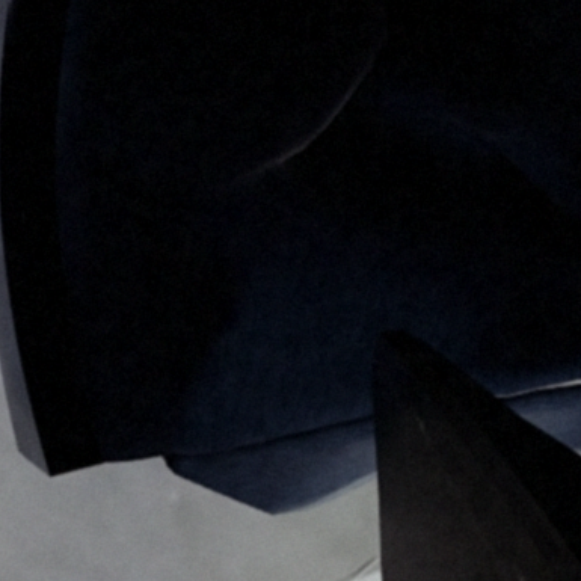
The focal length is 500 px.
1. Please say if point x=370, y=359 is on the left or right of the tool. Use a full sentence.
For alignment with point x=370, y=359, the direction of travel is right.
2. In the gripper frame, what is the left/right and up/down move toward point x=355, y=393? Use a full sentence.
The in-plane displacement from the gripper axis to point x=355, y=393 amounts to 0.042m to the right and 0.017m down.
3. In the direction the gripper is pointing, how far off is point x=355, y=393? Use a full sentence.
Depth-wise, along the approach, point x=355, y=393 lies in front of the fingers by 0.036m.
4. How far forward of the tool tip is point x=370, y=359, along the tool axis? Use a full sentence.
The axial distance from the jaws to point x=370, y=359 is 0.041m.
